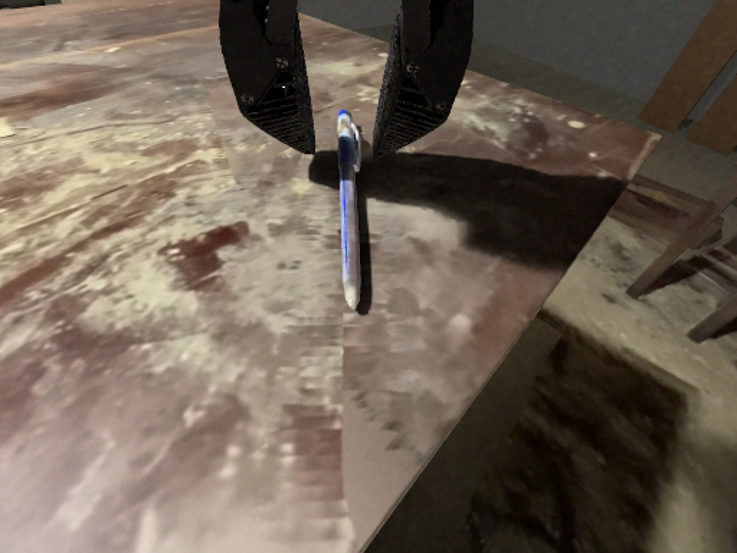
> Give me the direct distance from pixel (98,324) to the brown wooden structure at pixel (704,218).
1503 mm.
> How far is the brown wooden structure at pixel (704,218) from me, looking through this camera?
1108 mm.
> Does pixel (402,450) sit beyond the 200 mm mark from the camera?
No.
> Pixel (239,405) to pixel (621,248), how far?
1825 mm.
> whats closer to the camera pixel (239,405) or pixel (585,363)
Pixel (239,405).
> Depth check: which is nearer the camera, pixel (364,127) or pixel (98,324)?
Pixel (98,324).
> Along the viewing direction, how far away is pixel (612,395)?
1073 mm.
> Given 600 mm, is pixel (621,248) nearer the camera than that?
No.
